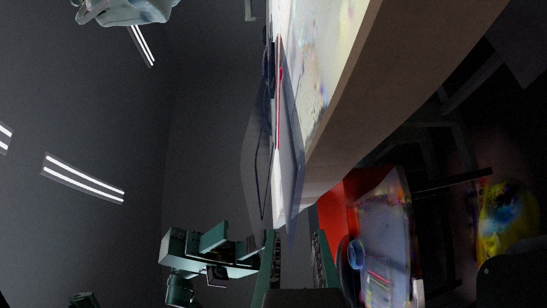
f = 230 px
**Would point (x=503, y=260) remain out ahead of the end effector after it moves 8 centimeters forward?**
No

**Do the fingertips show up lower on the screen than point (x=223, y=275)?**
No

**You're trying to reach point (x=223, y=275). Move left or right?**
Left

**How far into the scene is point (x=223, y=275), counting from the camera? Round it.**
Approx. 26 centimeters

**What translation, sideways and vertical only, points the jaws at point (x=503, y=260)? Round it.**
39 centimeters right and 18 centimeters down

